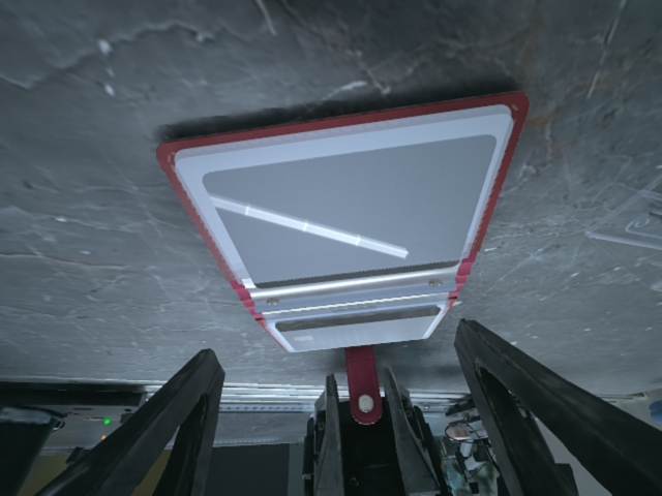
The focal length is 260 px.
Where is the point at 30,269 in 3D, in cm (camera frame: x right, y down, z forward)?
(-13.6, 1.0, 11.6)

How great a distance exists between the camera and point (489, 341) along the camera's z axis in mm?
82

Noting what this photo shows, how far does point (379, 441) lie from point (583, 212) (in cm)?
20.5

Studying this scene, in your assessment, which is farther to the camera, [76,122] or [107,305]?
[107,305]

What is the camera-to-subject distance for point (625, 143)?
0.285 ft

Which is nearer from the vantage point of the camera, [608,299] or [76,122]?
[76,122]

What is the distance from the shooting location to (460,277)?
119 millimetres

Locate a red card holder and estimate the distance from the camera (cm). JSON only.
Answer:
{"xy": [343, 189], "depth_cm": 8.0}

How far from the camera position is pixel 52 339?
169 mm

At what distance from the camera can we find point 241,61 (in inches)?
2.51

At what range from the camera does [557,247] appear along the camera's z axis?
0.418ft

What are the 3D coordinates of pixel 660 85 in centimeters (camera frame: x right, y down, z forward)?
(9.4, -4.7, 7.4)

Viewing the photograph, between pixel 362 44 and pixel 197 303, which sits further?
pixel 197 303

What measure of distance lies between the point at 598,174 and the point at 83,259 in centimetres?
21.2

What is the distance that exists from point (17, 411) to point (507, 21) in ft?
1.277

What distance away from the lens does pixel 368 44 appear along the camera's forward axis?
0.206ft

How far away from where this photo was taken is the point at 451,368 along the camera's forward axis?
10.76 inches

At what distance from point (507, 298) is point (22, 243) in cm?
24.7
